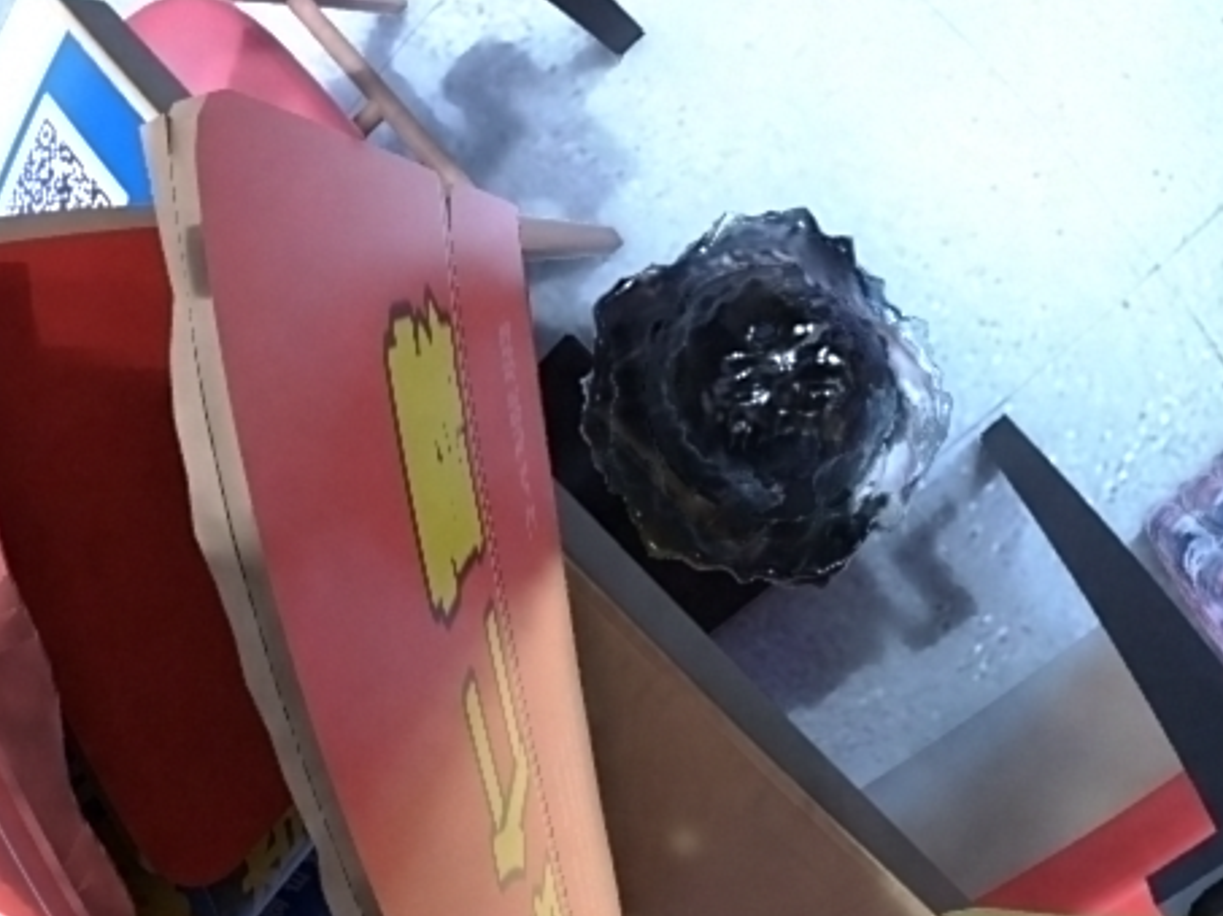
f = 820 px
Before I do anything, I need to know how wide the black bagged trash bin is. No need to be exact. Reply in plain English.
It's about 0.28 metres across.

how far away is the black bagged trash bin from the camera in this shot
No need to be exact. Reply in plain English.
About 0.87 metres.

